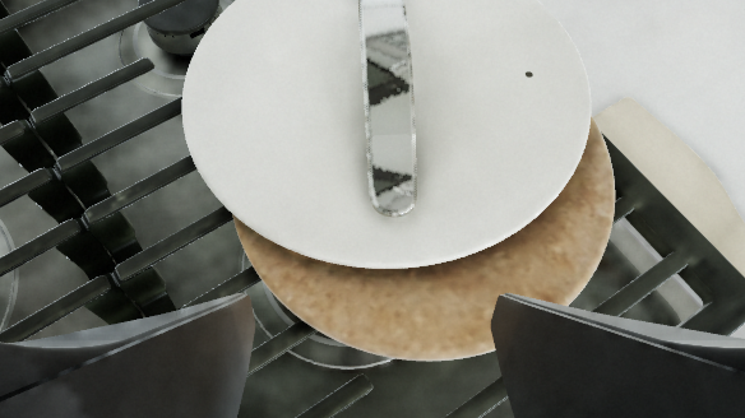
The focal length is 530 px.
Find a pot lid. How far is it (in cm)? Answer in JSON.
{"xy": [368, 82], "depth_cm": 23.0}
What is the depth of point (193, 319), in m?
0.084
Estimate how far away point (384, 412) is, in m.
0.285
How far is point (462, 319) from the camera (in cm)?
22.6
